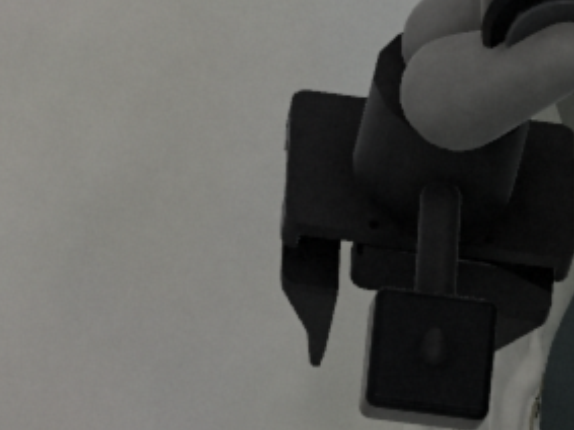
The point at (390, 349): less than 4 ft from camera? (Y/N) N
How far from the point at (313, 360) is the point at (410, 187)? About 0.4 ft
If I'm looking through this camera, how far away is the point at (420, 92)? About 5.0 ft
